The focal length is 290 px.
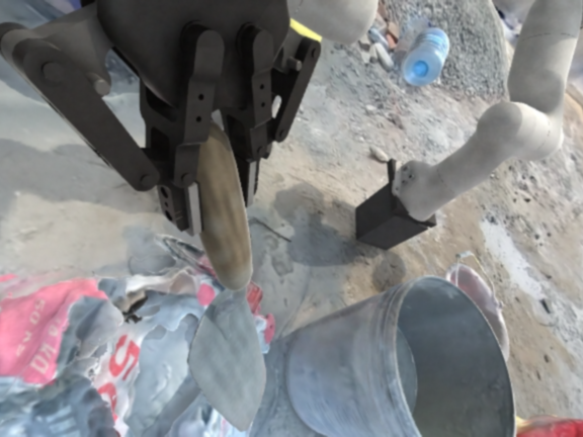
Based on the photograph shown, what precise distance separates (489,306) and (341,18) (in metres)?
0.957

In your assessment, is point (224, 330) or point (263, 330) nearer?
point (224, 330)

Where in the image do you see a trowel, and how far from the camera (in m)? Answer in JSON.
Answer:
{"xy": [216, 358], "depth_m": 0.243}

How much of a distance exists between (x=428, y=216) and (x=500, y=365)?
448 millimetres

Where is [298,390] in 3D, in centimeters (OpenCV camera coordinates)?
(1.8, 37.6, 62.8)

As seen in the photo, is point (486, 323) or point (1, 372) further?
point (486, 323)

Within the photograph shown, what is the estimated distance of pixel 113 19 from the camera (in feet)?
0.299

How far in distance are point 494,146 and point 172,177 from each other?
692 mm

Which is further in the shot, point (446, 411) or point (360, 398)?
point (446, 411)

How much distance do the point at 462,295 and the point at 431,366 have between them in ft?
0.692

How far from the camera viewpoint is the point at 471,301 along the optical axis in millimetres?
553

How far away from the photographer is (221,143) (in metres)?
0.155

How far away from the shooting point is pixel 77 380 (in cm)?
41.0

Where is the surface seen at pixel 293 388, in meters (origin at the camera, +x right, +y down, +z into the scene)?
(0.007, 0.384, 0.649)

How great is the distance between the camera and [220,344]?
0.248 metres

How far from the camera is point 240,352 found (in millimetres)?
277

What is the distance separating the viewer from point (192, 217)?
161mm

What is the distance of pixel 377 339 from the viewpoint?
44.8 centimetres
